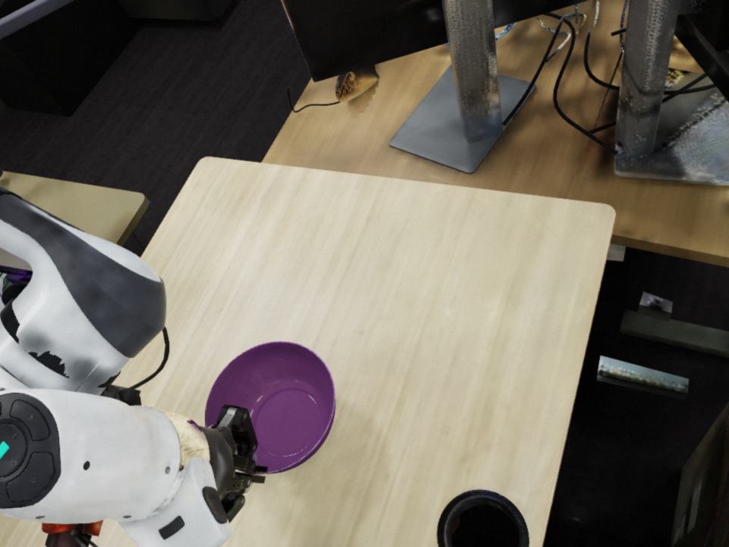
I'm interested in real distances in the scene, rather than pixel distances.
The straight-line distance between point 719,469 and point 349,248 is seventy centimetres.
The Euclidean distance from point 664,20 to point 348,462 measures sixty-five centimetres.
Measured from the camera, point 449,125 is one hundred fourteen centimetres away.
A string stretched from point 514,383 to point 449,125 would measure fifty-seven centimetres.
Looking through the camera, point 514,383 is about seventy-three centimetres away.
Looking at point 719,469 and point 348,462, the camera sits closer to point 348,462.
